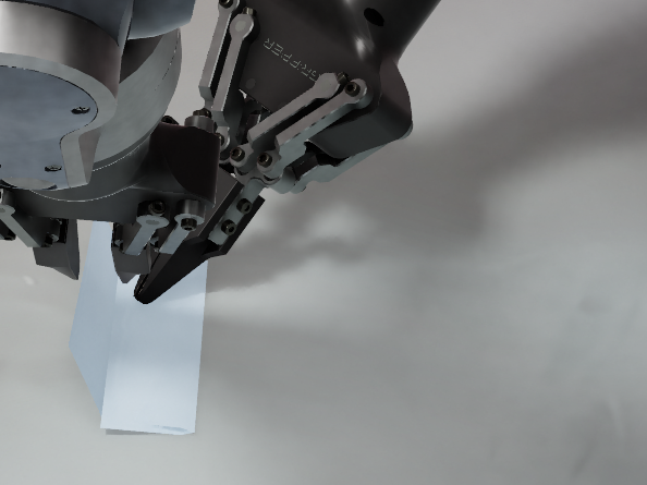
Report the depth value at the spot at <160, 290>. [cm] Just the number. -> 106.3
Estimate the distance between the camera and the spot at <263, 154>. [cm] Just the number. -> 103.9
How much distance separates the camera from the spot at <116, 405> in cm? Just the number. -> 101.4
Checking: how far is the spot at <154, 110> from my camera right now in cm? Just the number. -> 83.5
